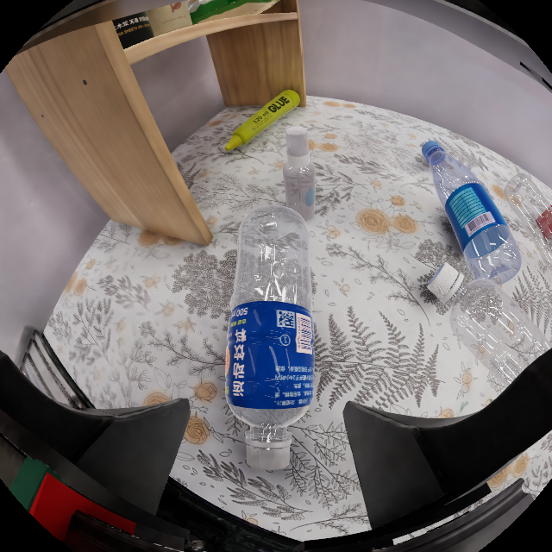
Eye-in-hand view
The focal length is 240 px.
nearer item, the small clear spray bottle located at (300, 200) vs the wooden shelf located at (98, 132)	The wooden shelf
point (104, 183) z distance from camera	0.210 m
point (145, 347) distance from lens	0.211 m
